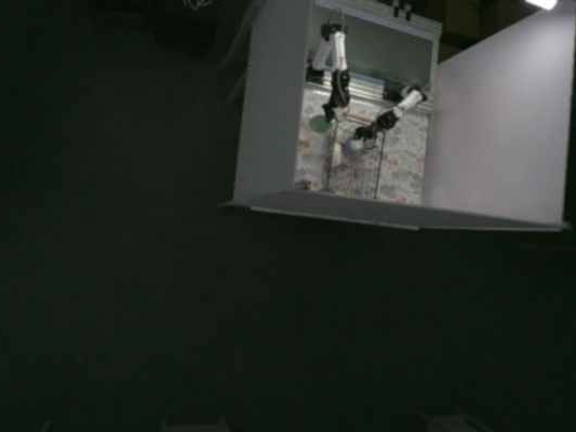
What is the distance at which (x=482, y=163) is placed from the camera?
2.21 meters

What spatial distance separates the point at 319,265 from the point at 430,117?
4.428 ft

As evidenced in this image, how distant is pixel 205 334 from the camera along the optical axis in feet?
9.47

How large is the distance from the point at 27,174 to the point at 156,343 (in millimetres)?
1372

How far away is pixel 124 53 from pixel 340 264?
219.4 centimetres

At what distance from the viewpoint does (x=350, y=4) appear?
8.101 feet

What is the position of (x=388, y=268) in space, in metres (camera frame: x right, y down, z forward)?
(0.841, 0.439, 3.402)

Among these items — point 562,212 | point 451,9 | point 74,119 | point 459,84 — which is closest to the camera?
point 562,212

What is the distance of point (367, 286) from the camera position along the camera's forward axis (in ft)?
10.94

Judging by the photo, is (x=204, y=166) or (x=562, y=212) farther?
(x=204, y=166)

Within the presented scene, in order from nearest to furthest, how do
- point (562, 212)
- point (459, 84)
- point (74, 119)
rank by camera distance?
1. point (562, 212)
2. point (459, 84)
3. point (74, 119)

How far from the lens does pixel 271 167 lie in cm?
160.7

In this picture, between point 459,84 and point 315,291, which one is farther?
point 315,291

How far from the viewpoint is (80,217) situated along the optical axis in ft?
8.65

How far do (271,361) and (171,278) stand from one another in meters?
0.98

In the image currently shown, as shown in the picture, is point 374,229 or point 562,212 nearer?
point 562,212

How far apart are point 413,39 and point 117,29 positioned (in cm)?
196.6

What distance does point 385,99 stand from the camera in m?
2.52

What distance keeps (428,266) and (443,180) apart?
1276 mm

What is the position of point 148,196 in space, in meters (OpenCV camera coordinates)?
(-0.955, -0.137, 2.780)

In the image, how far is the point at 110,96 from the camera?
2.71 metres

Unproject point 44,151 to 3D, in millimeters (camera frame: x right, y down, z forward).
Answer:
(-1546, -409, 2577)

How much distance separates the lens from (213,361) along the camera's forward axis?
9.515 ft
